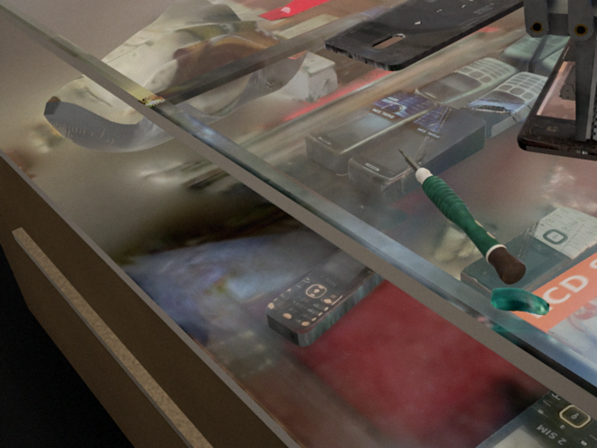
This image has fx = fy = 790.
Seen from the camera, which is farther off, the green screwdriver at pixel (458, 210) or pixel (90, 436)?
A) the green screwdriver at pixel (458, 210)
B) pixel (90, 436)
B)
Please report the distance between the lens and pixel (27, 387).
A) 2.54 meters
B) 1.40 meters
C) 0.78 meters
B)
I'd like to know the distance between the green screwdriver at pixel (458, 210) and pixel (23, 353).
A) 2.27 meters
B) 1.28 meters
B)
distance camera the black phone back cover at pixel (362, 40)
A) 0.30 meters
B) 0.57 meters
B)
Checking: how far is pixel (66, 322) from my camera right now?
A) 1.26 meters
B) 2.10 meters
A)
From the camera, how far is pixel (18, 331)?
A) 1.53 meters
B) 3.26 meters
A)
